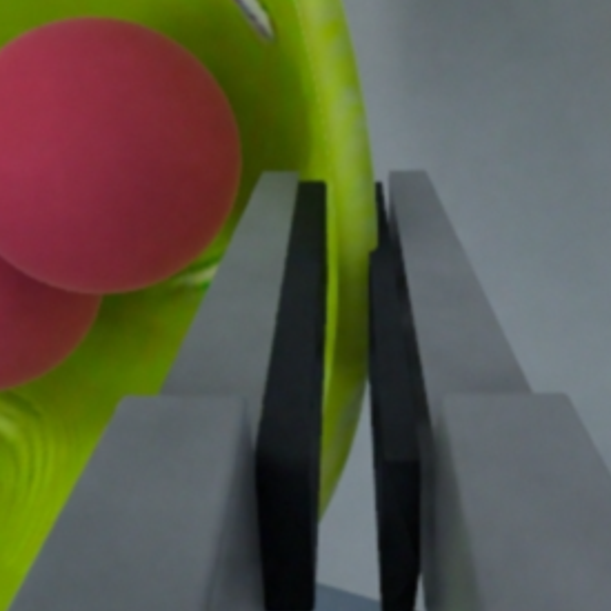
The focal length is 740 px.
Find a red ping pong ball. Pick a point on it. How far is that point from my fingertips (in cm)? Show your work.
Where the fingertips would meet: at (344, 229), depth ~ 8.3 cm
Red ping pong ball: at (43, 136), depth ~ 8.8 cm
Ahead = object depth - fingertip depth = 8.8 - 8.3 = 0.5 cm
Right of the fingertips ~ -3.6 cm
Down from the fingertips ~ -1.1 cm
Distance = sqrt(ahead**2 + right**2 + down**2) = sqrt(0.5**2 + (-3.6)**2 + (-1.1)**2) = 3.8 cm
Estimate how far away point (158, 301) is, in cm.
13.9
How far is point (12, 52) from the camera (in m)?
0.09
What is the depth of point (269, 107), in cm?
11.2
